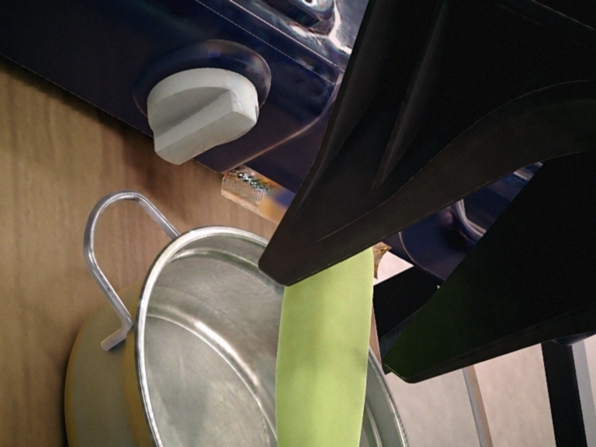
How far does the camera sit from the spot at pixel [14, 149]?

Maybe 0.64 m.

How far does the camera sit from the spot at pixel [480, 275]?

Maybe 0.63 m.

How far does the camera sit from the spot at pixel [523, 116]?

Maybe 0.55 m.

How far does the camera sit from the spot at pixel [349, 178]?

Maybe 0.60 m.

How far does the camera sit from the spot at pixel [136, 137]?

Maybe 0.69 m.

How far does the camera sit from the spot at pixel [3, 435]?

Maybe 0.60 m.

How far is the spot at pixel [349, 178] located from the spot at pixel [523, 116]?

0.06 m

